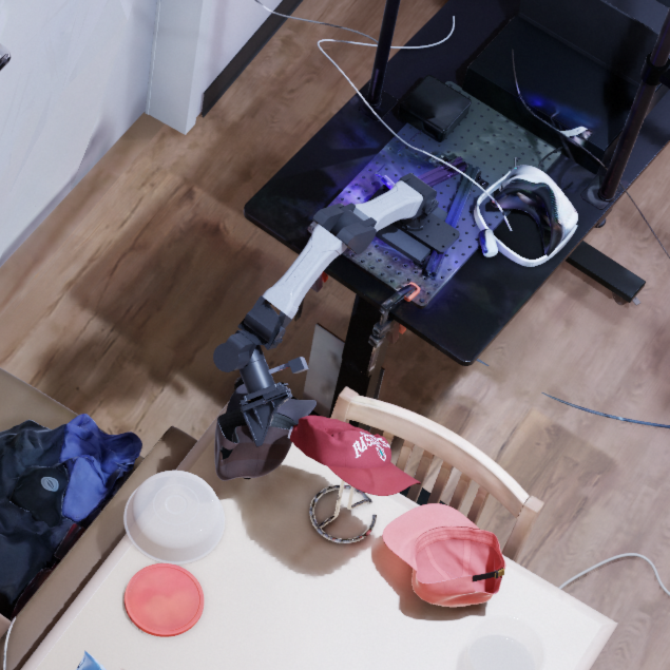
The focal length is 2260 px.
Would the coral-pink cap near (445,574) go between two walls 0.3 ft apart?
No.
